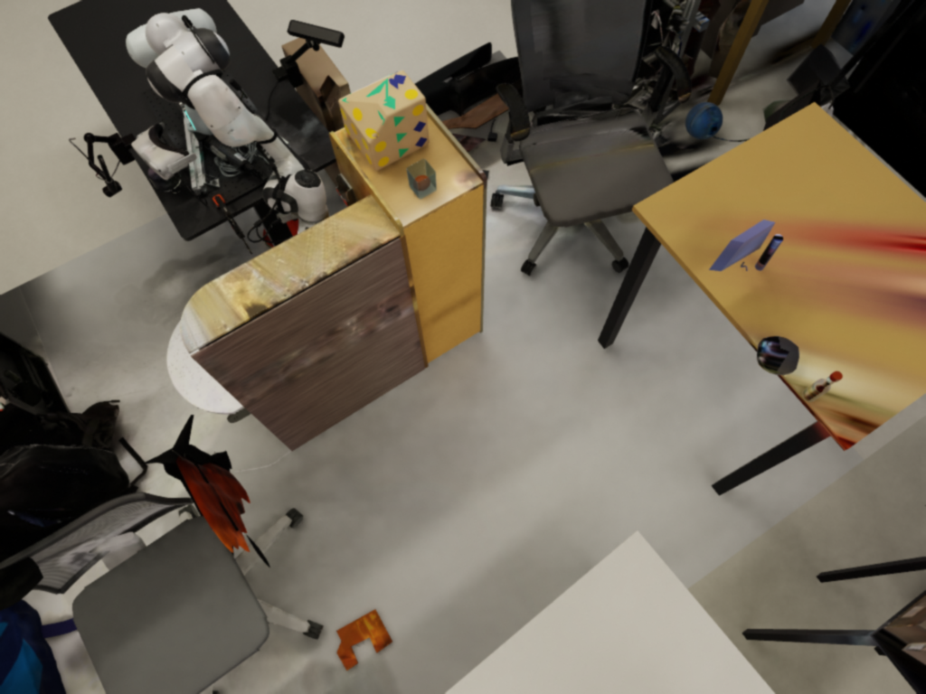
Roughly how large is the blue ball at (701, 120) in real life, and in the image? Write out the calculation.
Real span ≈ 16.0 cm
Edges: (685, 120), (722, 120)
Span in pixels = 722 - 685 = 37 px
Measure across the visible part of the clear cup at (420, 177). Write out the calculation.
Real span ≈ 9.3 cm
Edges: (413, 163), (430, 194)
Span in pixels = sqrt((430 - 413)^2 + (194 - 163)^2) = 35 px
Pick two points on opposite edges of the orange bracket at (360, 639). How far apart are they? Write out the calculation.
Real span ≈ 18.3 cm
Edges: (337, 653), (385, 626)
Span in pixels = sqrt((385 - 337)^2 + (653 - 626)^2) = 55 px
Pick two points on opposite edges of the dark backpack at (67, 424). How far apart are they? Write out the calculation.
Real span ≈ 28.0 cm
Edges: (39, 424), (114, 424)
Span in pixels = 114 - 39 = 75 px
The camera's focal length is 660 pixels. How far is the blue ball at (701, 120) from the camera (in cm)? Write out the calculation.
Depth = focal length * real span / span in pixels = 660 * 16.0 / 37 = 285.4 cm
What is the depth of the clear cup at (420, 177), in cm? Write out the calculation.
Depth = focal length * real span / span in pixels = 660 * 9.3 / 35 = 175.4 cm
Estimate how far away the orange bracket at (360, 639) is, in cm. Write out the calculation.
Depth = focal length * real span / span in pixels = 660 * 18.3 / 55 = 219.6 cm
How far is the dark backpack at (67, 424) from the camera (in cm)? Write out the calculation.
Depth = focal length * real span / span in pixels = 660 * 28.0 / 75 = 246.4 cm
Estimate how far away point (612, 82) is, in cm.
243.6
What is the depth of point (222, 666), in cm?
184.4
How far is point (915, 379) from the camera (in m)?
1.642
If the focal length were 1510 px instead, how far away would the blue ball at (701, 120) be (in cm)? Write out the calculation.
Depth = focal length * real span / span in pixels = 1510 * 16.0 / 37 = 653.0 cm
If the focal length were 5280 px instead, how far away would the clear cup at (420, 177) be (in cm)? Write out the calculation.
Depth = focal length * real span / span in pixels = 5280 * 9.3 / 35 = 1403.0 cm
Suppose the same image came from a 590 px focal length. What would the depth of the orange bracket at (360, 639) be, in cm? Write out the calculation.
Depth = focal length * real span / span in pixels = 590 * 18.3 / 55 = 196.3 cm
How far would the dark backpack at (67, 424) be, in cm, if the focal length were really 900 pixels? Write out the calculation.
Depth = focal length * real span / span in pixels = 900 * 28.0 / 75 = 336.0 cm
